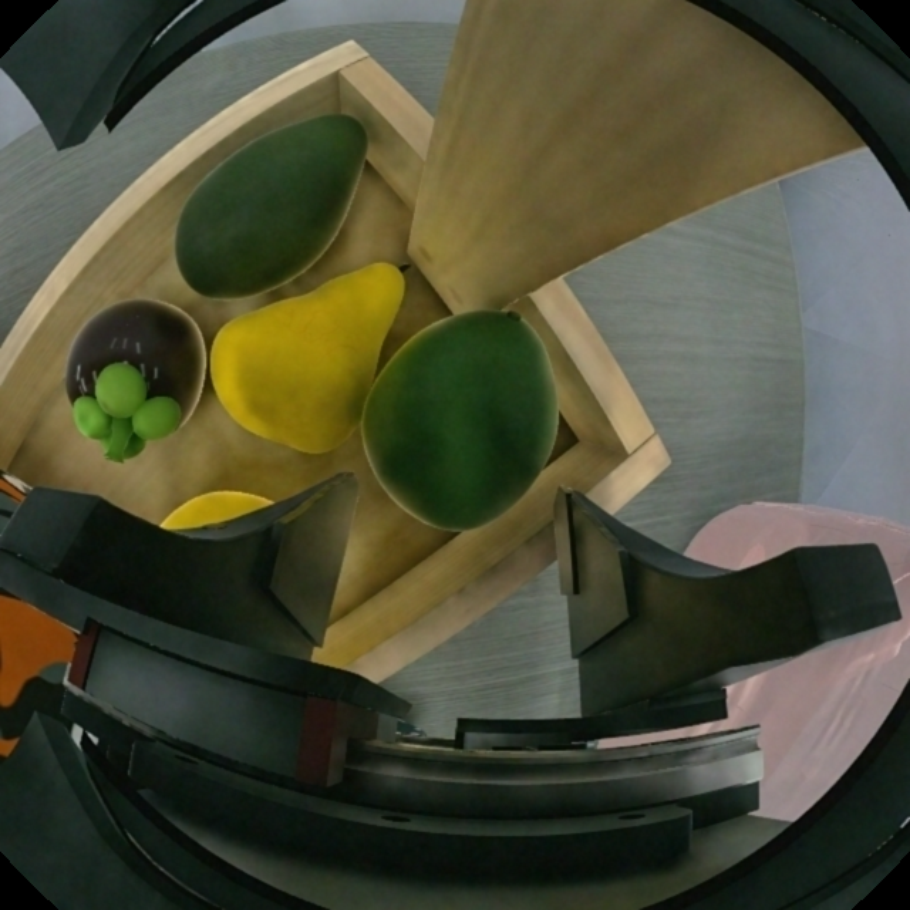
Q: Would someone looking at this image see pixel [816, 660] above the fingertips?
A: No.
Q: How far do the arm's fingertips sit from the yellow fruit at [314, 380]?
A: The straight-line distance between the gripper tips and the yellow fruit at [314, 380] is 5.8 cm.
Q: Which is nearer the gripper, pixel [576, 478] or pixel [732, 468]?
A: If you compare pixel [732, 468] and pixel [576, 478], the one nearest the gripper jaws is pixel [576, 478].
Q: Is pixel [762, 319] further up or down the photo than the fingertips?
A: In the photo, pixel [762, 319] appears further up.
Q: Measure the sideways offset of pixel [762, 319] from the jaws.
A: To be in line with pixel [762, 319], the fingertips should slide 19.9 cm right.
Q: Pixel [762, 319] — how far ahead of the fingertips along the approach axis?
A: In the pointing direction, the distance still to close between the jaws and pixel [762, 319] is 13.6 cm.
